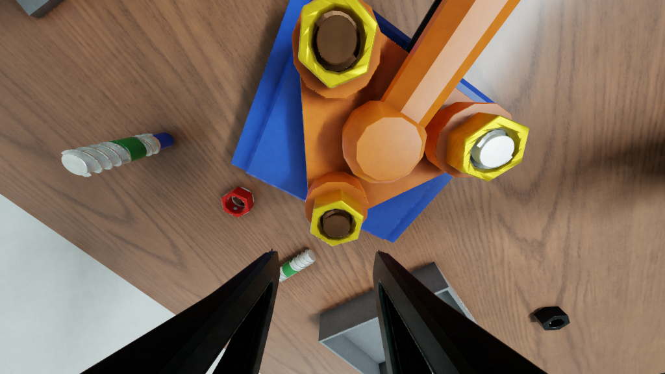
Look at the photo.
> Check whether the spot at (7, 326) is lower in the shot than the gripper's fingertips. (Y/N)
Y.
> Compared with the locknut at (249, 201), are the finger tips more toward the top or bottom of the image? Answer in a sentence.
The finger tips are closer to the bottom edge than the locknut at (249, 201).
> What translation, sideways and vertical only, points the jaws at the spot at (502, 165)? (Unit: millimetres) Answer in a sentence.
The horizontal and vertical correction to target the spot at (502, 165) is 90 mm right and 39 mm up.
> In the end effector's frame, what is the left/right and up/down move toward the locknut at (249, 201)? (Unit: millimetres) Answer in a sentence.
The sideways and vertical offset from the gripper's axis to the locknut at (249, 201) is 95 mm left and 41 mm down.
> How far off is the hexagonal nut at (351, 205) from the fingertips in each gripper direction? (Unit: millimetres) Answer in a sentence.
The end effector reaches the hexagonal nut at (351, 205) with its fingertips after moving 14 mm right, 13 mm up and 31 mm forward.
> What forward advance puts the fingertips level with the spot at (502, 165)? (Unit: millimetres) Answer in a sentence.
Moving straight along its axis, the tool tip reaches the level of the spot at (502, 165) after 28 mm.
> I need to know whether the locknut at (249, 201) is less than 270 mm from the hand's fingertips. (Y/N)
Y
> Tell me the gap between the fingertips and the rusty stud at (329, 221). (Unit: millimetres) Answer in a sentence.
The rusty stud at (329, 221) lies roughly 27 mm from the fingertips.
